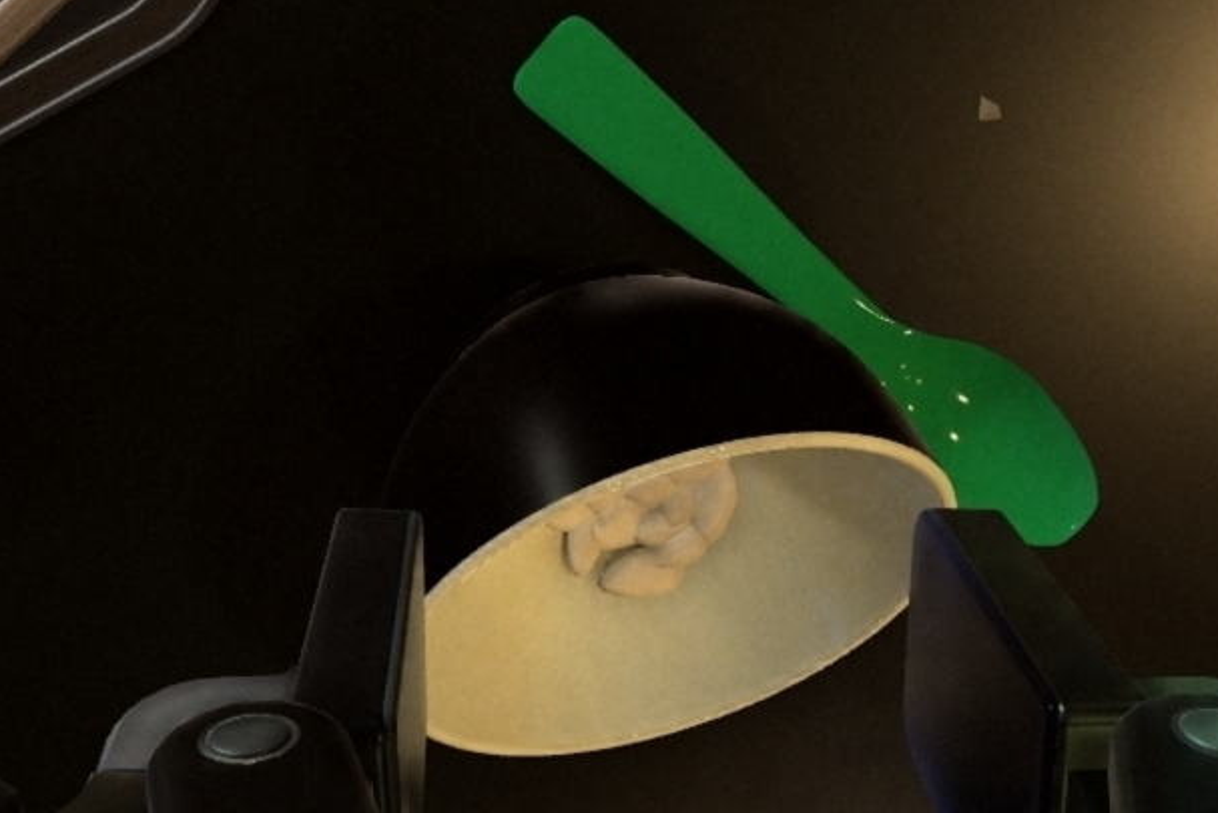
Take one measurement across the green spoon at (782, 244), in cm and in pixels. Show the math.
True span ≈ 15.7 cm
Opposite edges: (551, 30), (1083, 524)
Apparent span = √((1083 − 551)² + (524 − 30)²) = 726 px
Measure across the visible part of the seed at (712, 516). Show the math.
True span ≈ 1.6 cm
Opposite edges: (708, 543), (721, 470)
Apparent span = √((721 − 708)² + (543 − 470)²) = 74 px
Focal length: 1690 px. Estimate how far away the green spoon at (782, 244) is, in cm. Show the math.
Depth = focal length × true span / apparent span = 1690 × 15.7 / 726 = 36.5 cm
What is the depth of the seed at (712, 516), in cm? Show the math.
Depth = focal length × true span / apparent span = 1690 × 1.6 / 74 = 36.5 cm
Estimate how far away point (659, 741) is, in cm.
38.6
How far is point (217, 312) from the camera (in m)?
0.38
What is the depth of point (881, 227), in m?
0.37
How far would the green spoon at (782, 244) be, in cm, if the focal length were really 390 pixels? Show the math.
Depth = focal length × true span / apparent span = 390 × 15.7 / 726 = 8.4 cm
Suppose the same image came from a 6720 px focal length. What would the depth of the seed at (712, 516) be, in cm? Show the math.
Depth = focal length × true span / apparent span = 6720 × 1.6 / 74 = 145.3 cm
